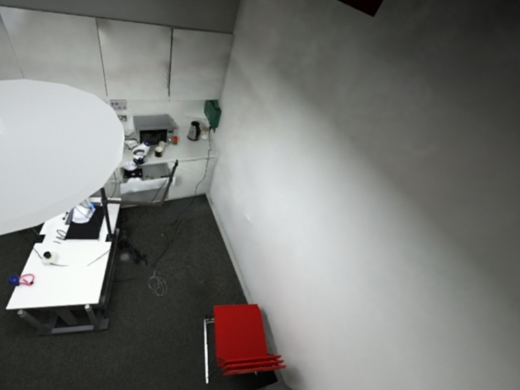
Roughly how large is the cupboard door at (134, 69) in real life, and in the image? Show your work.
True size ≈ 71.0 cm
Endpoints: (134, 22), (134, 99)
Size in pixels = 99 − 22 = 77 px
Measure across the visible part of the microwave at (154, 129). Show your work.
True size ≈ 44.8 cm
Endpoints: (134, 130), (173, 129)
Size in pixels = √((173 − 134)² + (130 − 129)²) = 39 px
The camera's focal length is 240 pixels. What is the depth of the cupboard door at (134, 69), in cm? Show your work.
Distance = focal length × true size ÷ size in pixels = 240 × 71.0 ÷ 77 = 221.3 cm
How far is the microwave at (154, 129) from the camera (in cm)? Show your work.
Distance = focal length × true size ÷ size in pixels = 240 × 44.8 ÷ 39 = 275.7 cm
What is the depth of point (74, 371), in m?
2.11
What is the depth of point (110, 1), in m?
1.86
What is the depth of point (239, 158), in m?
2.59
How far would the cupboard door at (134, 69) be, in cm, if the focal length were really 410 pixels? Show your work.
Distance = focal length × true size ÷ size in pixels = 410 × 71.0 ÷ 77 = 378.1 cm
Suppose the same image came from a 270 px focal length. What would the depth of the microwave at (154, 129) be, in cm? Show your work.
Distance = focal length × true size ÷ size in pixels = 270 × 44.8 ÷ 39 = 310.2 cm
